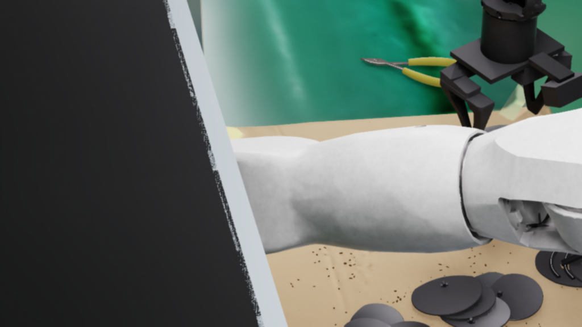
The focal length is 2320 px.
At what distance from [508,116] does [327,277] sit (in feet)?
1.131

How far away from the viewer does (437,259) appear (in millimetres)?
2368

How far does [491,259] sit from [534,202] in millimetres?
502

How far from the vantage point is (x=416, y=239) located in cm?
189.0

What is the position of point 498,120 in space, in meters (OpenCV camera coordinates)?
(0.229, -0.048, 2.560)

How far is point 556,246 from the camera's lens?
1864mm

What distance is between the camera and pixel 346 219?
1.909 metres

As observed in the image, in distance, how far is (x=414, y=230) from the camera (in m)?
1.883

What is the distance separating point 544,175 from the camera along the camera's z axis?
180.8 centimetres

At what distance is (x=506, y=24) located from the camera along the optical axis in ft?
7.779

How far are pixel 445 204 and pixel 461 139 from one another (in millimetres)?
56

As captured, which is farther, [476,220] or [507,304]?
[507,304]

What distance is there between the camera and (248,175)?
6.397 ft

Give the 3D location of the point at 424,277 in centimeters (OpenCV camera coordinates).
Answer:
(13.5, 11.5, 234.6)

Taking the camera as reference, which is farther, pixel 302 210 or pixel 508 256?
pixel 508 256

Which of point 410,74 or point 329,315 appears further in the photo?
point 410,74

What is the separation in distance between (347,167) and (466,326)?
0.423 meters
